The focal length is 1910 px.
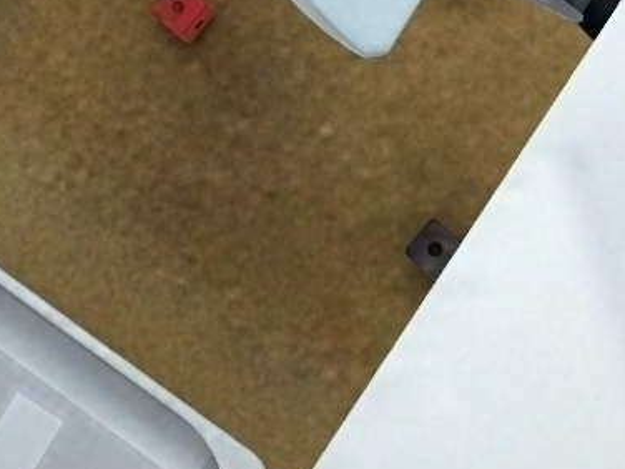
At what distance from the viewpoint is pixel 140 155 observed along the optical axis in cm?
149.5

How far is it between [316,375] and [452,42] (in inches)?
10.84

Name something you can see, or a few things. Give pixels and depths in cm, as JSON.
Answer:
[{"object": "red block", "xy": [180, 7], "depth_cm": 146.7}]

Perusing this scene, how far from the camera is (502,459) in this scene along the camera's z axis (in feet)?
2.67

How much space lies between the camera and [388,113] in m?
1.47

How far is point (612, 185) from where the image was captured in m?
0.81

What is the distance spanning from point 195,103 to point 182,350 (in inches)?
7.53

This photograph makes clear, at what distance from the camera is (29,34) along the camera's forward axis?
1.52 metres

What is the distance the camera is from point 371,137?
146.7cm

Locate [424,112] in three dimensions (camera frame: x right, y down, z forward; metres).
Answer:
(0.086, -0.094, 1.462)

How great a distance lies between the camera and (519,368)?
813 millimetres

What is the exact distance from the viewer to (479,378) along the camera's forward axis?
81.6 cm

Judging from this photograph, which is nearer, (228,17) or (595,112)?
(595,112)

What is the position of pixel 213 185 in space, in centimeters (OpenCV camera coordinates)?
(-7.7, -3.8, 148.4)

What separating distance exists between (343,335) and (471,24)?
0.845 feet

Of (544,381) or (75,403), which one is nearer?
(544,381)

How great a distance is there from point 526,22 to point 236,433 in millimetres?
384
